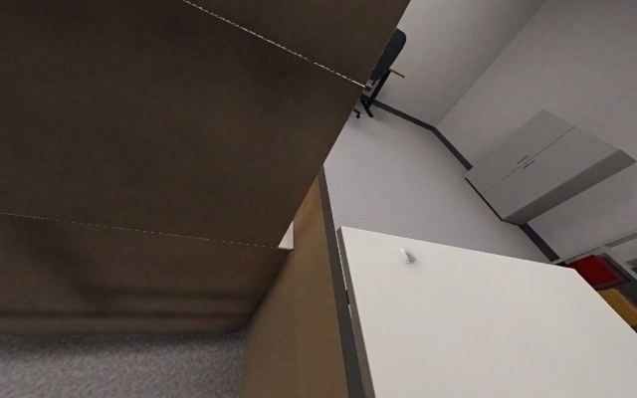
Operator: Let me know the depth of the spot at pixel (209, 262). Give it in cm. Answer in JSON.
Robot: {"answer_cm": 40.0}
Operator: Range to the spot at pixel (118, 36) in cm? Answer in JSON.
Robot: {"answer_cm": 14.9}
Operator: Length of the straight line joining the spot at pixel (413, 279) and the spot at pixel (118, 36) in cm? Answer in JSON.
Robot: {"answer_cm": 57.2}
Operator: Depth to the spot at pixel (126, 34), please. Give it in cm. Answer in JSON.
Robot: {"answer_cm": 14.9}
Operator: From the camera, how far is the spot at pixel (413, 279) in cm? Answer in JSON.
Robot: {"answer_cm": 47.3}
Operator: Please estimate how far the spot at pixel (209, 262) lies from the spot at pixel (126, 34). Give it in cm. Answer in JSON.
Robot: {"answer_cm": 35.5}
